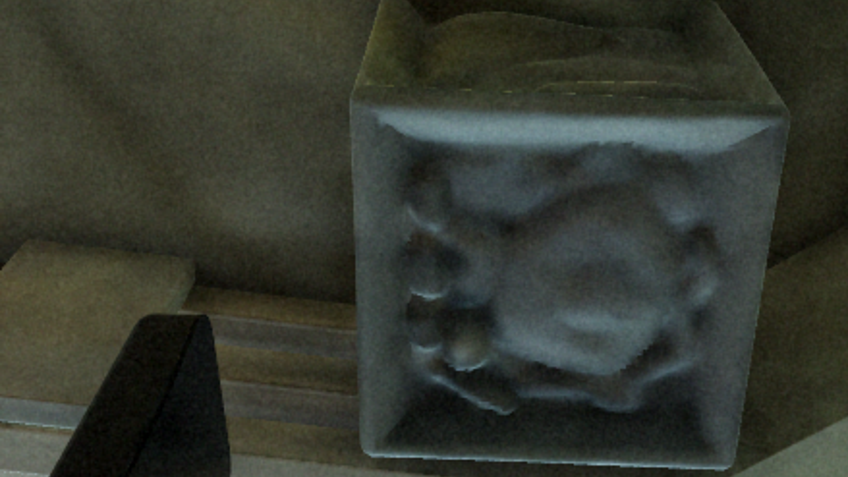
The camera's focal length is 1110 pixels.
Query: How far into the scene is the grey block seen at [518, 149], counting from the camera?
Result: The depth is 5.6 inches.
Query: Looking at the image, is point [0, 319] situated on the gripper's left or right?
Result: Left.
Query: For alignment with point [375, 271], is a rightward move of the end effector required? Answer yes or no.
Result: No.
Query: left shift needed to align gripper with point [114, 275]? Answer yes or no.
Result: Yes.
Query: How deep is point [375, 271] relative to the fingertips, in the gripper's pointing direction?
Result: Around 0.9 inches forward.
